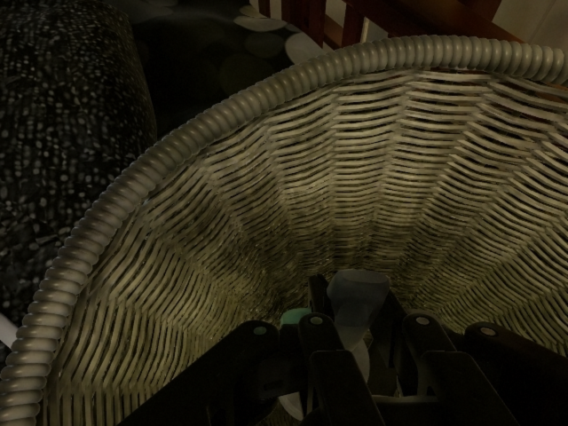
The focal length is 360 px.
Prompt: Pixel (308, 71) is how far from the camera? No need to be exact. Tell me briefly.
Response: Seen from the camera, pixel (308, 71) lies at a depth of 15 centimeters.

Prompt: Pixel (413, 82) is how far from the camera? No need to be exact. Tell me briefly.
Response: Seen from the camera, pixel (413, 82) lies at a depth of 16 centimeters.

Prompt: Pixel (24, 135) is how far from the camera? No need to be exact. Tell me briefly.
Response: Seen from the camera, pixel (24, 135) lies at a depth of 34 centimeters.

